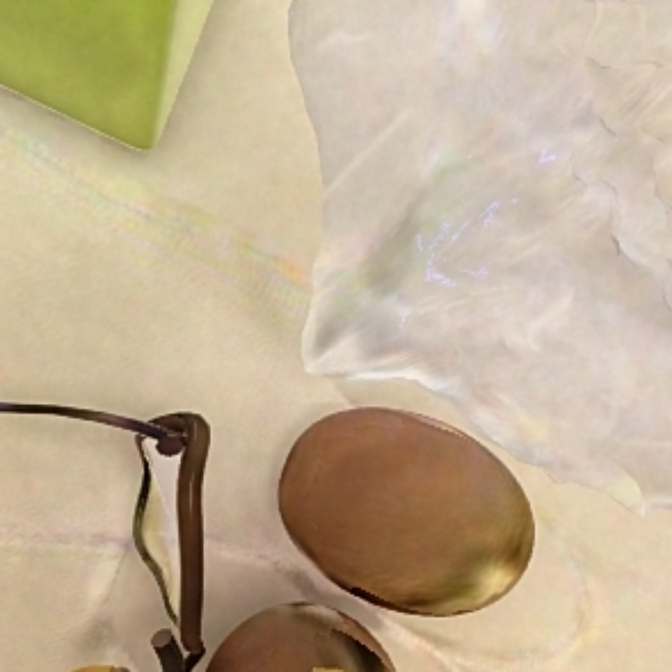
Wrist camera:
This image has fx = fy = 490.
<question>How far from the camera would you say pixel column 515, row 510 is? Measure in centimeters. Digits only.</question>
<answer>15.2</answer>
<question>What's nearer the camera in this picture, the dark framed glasses near column 168, row 444 or pixel column 465, row 590?</question>
<answer>dark framed glasses near column 168, row 444</answer>
<question>Please give distance of pixel column 426, row 501 from the dark framed glasses near column 168, row 444. Measure in centimeters. Digits only.</question>
<answer>7.1</answer>
<question>If I'm looking through this camera, how far away is pixel column 147, row 72? Measure in centimeters. Digits only.</question>
<answer>12.7</answer>
<question>the depth at pixel column 426, row 501? Measure in centimeters. Digits only.</question>
<answer>13.6</answer>
<question>Please tell me the depth of pixel column 492, row 600 as seen from the camera. Measure in centimeters. Digits only.</question>
<answer>15.0</answer>
<question>How far does the camera sit from pixel column 101, row 42? Measure in centimeters. Digits only.</question>
<answer>12.0</answer>
<question>Guess how far pixel column 412, row 586 is from the lens. Measure in centimeters. Digits only.</question>
<answer>13.5</answer>
